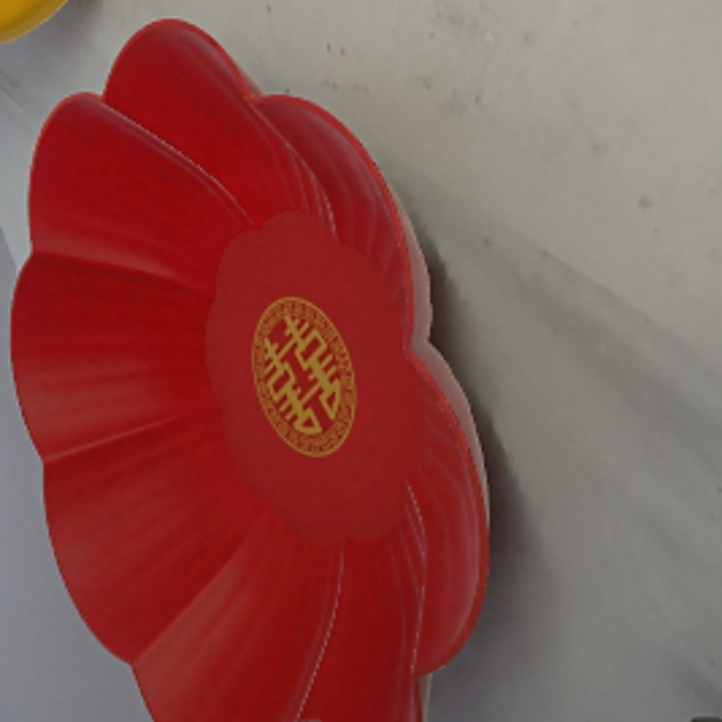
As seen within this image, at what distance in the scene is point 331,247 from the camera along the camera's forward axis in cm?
30.9

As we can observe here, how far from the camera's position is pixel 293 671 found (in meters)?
0.345

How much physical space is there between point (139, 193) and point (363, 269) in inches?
4.42

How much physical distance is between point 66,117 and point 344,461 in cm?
16.3

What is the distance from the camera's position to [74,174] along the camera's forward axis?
35.5 centimetres

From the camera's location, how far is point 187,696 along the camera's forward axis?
0.365 meters

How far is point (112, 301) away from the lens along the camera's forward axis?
1.269 ft

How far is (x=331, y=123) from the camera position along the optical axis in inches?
8.69

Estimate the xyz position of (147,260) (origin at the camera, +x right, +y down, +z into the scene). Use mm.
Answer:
(-85, -44, 371)

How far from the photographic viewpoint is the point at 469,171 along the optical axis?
258 millimetres

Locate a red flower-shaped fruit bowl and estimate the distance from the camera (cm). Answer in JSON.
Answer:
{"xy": [266, 590], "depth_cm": 36.8}

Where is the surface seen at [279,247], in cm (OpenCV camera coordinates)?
(-2.9, -4.4, 33.0)

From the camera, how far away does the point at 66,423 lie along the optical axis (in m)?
0.397
